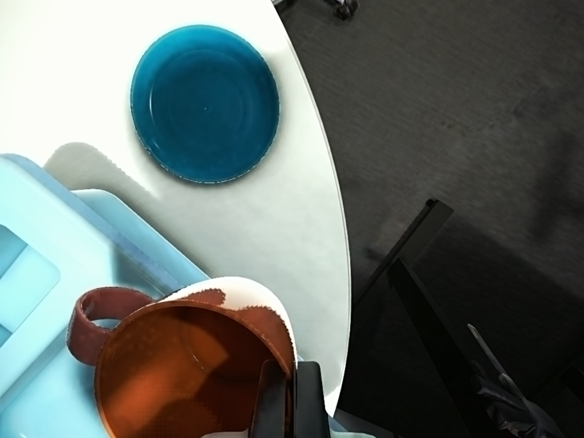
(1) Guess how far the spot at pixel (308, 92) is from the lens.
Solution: Approximately 233 millimeters.
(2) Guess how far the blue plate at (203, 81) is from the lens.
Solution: That's 230 millimeters.
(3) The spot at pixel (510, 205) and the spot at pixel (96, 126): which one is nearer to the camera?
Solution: That's the spot at pixel (96, 126).
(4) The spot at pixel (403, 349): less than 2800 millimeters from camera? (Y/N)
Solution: Y
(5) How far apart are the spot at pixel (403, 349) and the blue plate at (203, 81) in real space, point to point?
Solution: My estimate is 1529 millimeters.
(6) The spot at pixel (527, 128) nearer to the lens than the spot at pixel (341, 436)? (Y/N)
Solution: N
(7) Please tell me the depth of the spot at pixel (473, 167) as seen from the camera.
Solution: The spot at pixel (473, 167) sits about 1274 millimeters away.
